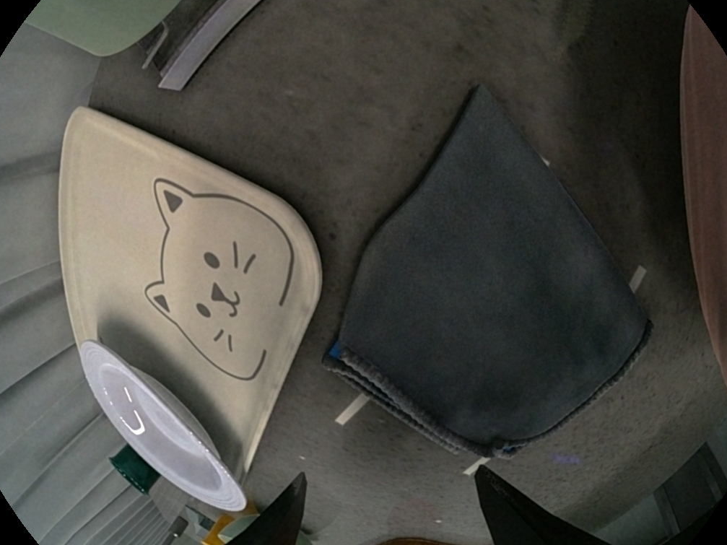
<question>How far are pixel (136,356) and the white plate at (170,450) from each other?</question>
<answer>0.140 m</answer>
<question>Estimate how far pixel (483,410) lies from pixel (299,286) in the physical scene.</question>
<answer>0.103 m</answer>
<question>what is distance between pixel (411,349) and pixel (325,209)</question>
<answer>0.068 m</answer>
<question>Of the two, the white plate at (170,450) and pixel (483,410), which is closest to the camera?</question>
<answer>pixel (483,410)</answer>
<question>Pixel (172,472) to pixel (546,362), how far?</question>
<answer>0.385 m</answer>
